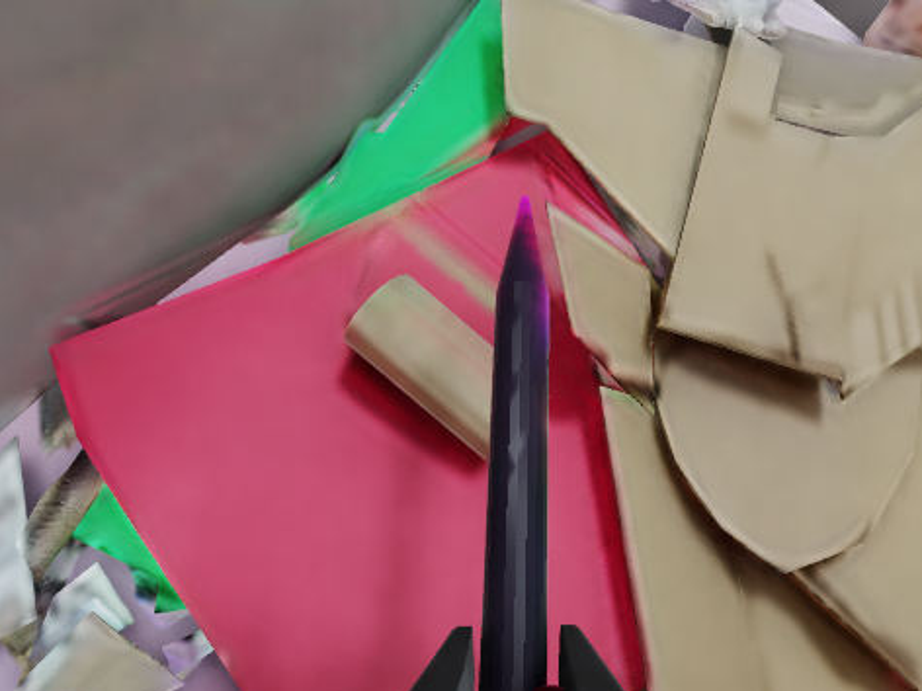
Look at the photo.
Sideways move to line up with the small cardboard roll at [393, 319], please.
I'd say 4.2 cm left.
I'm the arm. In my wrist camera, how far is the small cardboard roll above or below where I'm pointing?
Around 3.3 cm up, I think.
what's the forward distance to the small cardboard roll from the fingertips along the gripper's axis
Approx. 11.7 cm.
